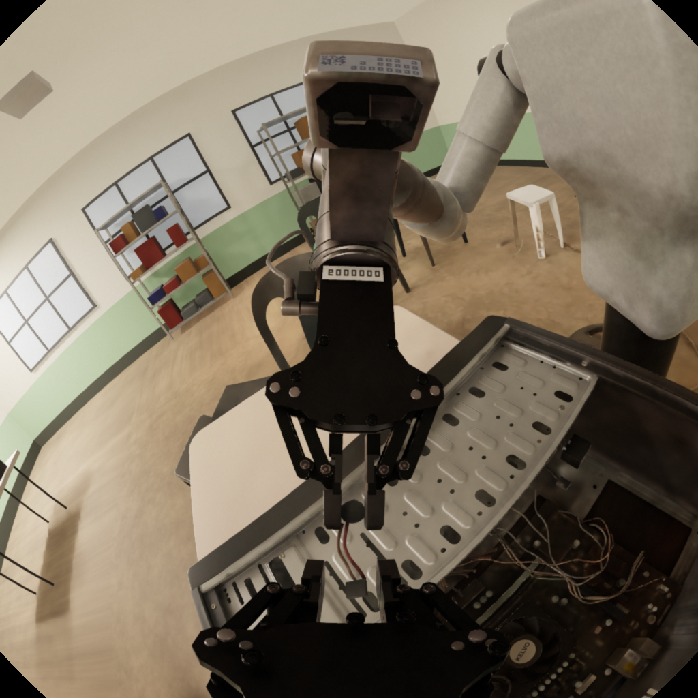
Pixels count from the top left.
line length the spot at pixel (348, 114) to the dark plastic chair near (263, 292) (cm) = 109
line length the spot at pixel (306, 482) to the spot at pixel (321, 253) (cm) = 19
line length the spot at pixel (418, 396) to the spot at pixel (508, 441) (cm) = 13
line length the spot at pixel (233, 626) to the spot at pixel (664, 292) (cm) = 41
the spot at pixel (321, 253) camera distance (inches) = 7
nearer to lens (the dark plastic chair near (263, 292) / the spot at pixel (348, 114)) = spot at pixel (348, 114)
